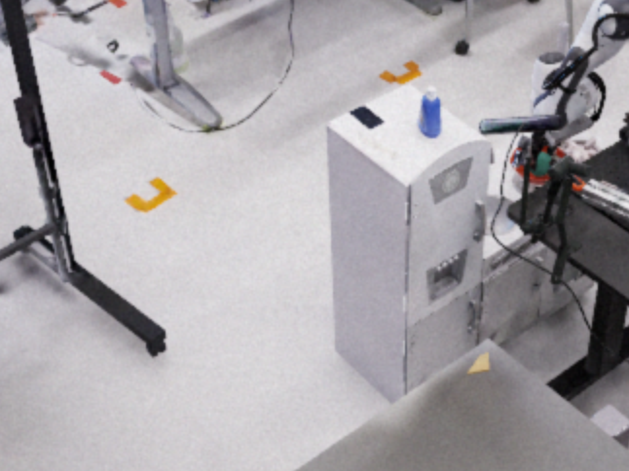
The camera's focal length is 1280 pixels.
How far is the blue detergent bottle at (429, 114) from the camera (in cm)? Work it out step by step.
Real span ≈ 9.6 cm
Endpoints: (429, 99), (429, 138)
Apparent span = 138 - 99 = 39 px
Depth = focal length * real span / apparent span = 1280 * 9.6 / 39 = 315.1 cm
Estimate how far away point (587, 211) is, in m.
2.94
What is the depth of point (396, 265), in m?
3.10
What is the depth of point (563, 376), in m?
3.44
